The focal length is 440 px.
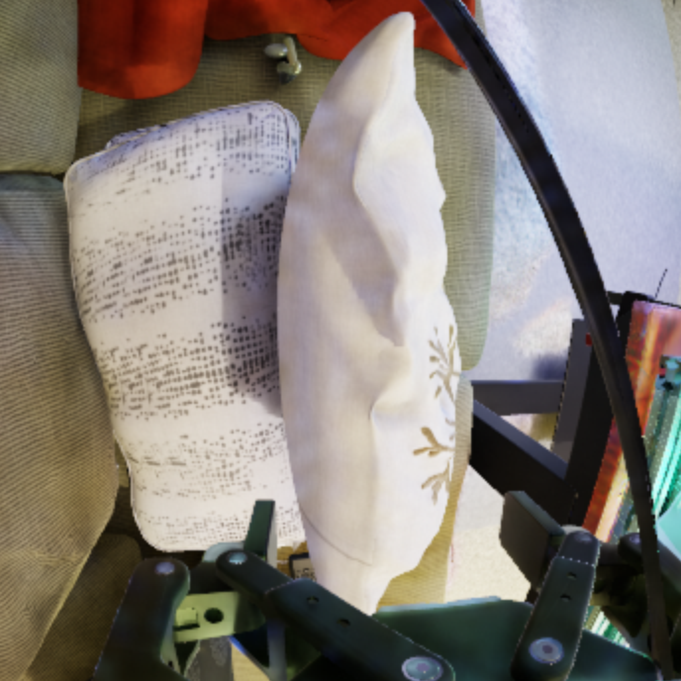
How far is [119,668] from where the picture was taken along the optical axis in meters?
0.055

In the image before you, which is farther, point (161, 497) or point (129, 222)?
point (161, 497)

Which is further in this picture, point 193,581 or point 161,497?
point 161,497

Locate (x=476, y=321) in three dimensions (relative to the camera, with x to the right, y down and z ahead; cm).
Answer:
(21.1, -3.3, 66.2)

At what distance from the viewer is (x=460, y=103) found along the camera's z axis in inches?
23.07

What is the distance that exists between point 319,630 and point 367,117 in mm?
206

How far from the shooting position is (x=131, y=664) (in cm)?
5.7

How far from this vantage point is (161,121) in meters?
0.523

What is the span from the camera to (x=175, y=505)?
483 mm

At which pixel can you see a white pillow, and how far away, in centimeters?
(361, 288), 22.0 centimeters

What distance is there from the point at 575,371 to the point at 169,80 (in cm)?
110.9

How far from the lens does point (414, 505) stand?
23.1 cm

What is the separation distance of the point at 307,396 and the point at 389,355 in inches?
2.66

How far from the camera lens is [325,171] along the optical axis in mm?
216

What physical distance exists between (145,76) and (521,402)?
1.047m

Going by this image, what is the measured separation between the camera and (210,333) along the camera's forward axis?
0.424m

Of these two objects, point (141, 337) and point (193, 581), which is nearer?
point (193, 581)

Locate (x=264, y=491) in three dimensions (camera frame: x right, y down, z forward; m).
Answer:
(-0.092, 0.182, 0.499)
